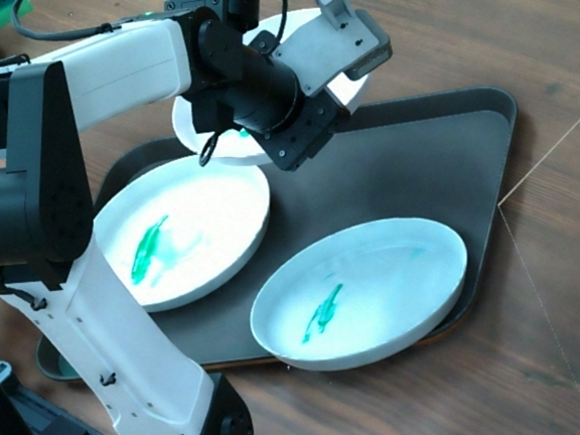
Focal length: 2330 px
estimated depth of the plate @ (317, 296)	6 ft
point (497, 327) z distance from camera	6 ft
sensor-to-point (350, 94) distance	6 ft
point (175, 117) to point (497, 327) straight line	1 ft
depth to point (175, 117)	7 ft
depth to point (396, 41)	7 ft
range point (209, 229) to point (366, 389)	1 ft
